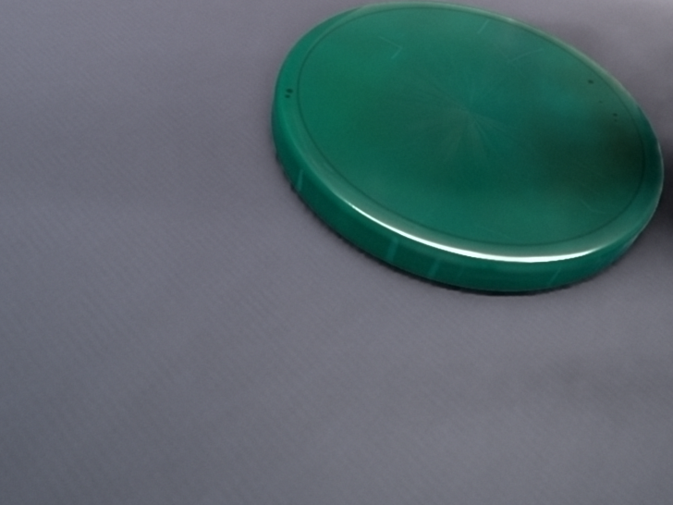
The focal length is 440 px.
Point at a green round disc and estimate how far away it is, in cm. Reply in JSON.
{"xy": [393, 140], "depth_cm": 9.1}
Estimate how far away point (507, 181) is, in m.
0.089
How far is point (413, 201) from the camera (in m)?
0.082
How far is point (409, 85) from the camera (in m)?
0.101
